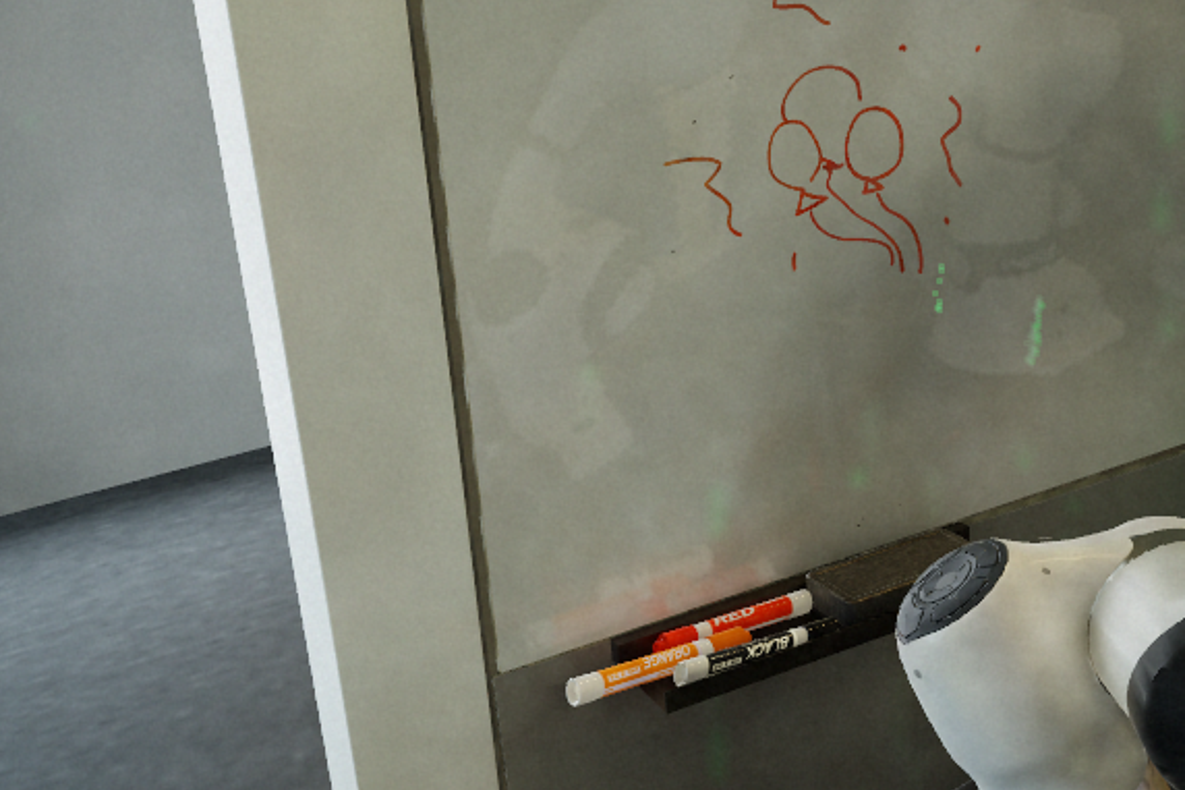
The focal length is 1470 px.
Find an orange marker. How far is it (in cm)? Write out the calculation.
Location: (620, 681)
Opposite edges: (568, 694), (712, 646)
Apparent span = √((712 − 568)² + (694 − 646)²) = 152 px
True span ≈ 10.5 cm
Depth = focal length × true span ÷ apparent span = 1470 × 10.5 ÷ 152 = 101.5 cm
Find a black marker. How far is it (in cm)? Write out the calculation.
Location: (790, 639)
Opposite edges: (673, 676), (805, 630)
Apparent span = √((805 − 673)² + (676 − 630)²) = 140 px
True span ≈ 9.7 cm
Depth = focal length × true span ÷ apparent span = 1470 × 9.7 ÷ 140 = 101.8 cm
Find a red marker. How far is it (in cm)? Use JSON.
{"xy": [786, 604], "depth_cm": 104.9}
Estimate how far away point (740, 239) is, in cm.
96.3
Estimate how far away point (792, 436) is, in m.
1.04
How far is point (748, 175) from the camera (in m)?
0.95
